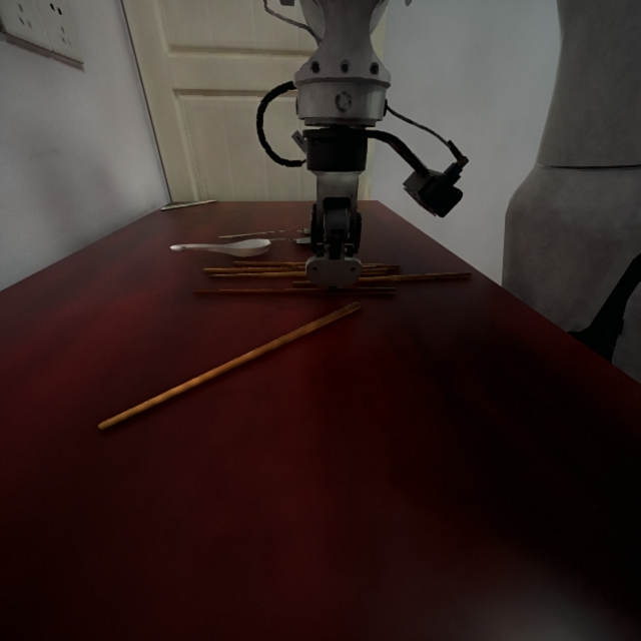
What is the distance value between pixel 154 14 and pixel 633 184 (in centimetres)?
96.9

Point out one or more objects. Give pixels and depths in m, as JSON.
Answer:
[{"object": "cream door", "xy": [160, 84], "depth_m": 0.715}, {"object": "white ceramic spoon", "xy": [252, 250], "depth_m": 0.432}]

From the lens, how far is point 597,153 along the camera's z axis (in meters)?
0.288

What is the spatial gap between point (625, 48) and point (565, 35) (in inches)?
3.58

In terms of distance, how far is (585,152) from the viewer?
0.972 ft

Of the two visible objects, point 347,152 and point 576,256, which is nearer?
point 347,152

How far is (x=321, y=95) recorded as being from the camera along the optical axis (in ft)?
0.712

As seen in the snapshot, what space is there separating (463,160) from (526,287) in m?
0.233

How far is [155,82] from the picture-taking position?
2.336ft

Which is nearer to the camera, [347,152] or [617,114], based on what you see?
[347,152]

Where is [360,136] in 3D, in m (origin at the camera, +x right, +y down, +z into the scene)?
(0.033, -0.154, 0.237)

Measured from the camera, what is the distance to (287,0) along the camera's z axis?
0.213 metres

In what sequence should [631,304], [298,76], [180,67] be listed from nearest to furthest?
[298,76] < [631,304] < [180,67]

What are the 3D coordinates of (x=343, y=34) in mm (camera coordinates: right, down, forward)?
(15, -194, 192)

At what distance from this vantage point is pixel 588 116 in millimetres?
288

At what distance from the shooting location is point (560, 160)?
0.322 meters

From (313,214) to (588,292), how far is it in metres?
0.327

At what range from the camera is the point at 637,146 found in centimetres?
26.4
